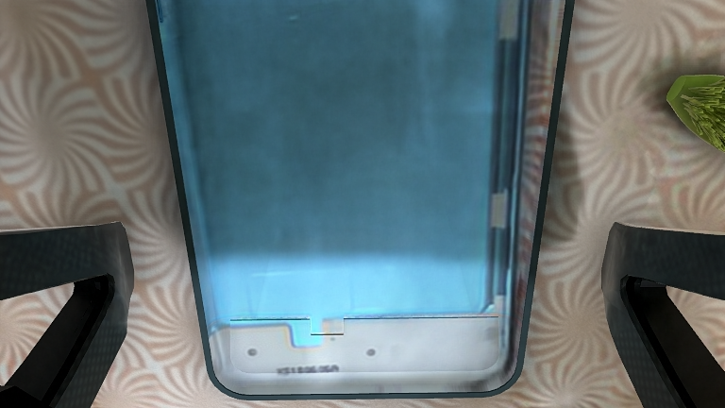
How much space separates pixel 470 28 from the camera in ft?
0.300

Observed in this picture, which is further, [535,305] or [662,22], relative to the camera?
[535,305]

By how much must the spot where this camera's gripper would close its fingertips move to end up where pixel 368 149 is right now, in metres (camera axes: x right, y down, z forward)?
(0.001, -0.021, 0.005)

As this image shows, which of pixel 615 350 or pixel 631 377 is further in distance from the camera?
pixel 615 350

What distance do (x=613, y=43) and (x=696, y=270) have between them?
48mm

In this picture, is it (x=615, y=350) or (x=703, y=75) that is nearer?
(x=703, y=75)

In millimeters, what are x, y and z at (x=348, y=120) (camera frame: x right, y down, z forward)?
(-3, -17, 98)

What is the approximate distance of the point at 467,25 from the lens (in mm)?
91

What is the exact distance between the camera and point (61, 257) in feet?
0.245

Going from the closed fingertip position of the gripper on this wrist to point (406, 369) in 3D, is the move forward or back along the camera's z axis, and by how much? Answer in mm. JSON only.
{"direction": "forward", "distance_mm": 25}

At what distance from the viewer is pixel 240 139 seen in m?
0.099

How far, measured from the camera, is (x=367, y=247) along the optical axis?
0.109 m

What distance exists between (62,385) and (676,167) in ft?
0.403

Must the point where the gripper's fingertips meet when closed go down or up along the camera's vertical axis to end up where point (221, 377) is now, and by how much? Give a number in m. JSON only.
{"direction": "down", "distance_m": 0.032}

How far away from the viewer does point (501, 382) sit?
11.8 cm

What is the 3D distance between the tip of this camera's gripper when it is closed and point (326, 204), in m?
0.016

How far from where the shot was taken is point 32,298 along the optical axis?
11.5 centimetres

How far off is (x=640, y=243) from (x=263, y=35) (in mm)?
78

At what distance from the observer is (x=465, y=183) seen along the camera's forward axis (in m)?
0.103

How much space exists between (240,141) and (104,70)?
0.030 meters

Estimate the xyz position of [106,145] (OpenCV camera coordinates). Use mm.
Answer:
(-54, -12, 101)

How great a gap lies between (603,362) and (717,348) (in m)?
0.028

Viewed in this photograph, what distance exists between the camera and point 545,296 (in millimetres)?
115

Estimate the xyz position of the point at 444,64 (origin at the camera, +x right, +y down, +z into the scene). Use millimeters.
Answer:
(16, -27, 94)
